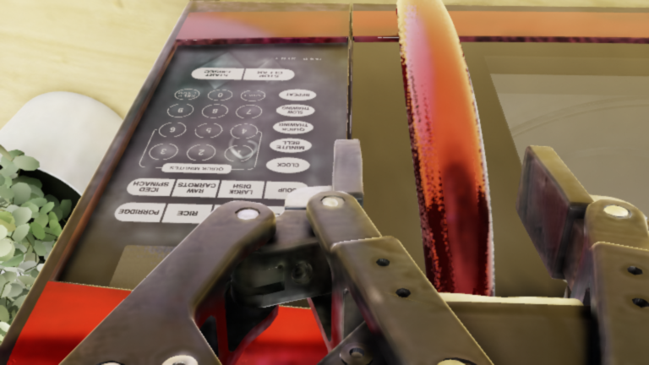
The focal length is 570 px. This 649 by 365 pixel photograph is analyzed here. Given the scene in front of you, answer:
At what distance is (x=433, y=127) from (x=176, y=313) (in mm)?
111

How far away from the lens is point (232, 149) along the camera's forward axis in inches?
9.39

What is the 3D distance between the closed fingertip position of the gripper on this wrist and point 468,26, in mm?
174

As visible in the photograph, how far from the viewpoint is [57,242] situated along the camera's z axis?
19.5cm

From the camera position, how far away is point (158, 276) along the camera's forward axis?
0.330 feet

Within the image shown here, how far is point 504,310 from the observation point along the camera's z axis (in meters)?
0.097

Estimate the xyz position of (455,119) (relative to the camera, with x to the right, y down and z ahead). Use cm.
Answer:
(4.1, -2.0, 17.9)

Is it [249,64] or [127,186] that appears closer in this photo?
[127,186]

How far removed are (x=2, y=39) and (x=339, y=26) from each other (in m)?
0.248

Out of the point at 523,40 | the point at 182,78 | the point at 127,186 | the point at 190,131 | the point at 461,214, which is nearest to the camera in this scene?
the point at 461,214

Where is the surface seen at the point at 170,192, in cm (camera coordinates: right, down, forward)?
(-5.9, 0.4, 21.8)

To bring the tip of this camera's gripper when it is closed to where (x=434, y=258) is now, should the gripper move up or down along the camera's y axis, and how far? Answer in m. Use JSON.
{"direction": "down", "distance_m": 0.025}

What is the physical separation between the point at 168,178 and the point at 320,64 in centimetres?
10.9

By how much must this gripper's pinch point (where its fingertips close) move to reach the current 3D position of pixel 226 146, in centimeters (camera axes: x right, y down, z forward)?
(-7.6, -1.1, 6.8)

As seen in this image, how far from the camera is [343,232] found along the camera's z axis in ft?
0.372

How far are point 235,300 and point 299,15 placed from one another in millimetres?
238

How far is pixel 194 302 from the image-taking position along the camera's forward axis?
3.74 inches

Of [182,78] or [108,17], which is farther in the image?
[108,17]

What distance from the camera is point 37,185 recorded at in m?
0.357

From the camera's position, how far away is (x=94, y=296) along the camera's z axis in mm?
176

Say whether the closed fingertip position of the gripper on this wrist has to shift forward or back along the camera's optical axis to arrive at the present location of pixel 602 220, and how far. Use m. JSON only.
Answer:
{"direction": "back", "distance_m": 0.052}

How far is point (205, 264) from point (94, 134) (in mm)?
332

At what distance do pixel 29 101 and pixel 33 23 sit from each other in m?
0.061

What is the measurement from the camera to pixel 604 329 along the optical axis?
0.276 ft

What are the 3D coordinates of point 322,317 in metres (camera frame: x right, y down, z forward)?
(0.000, 0.030, 0.126)

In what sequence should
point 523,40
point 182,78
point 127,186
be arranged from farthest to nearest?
1. point 523,40
2. point 182,78
3. point 127,186

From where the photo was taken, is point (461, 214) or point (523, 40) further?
point (523, 40)
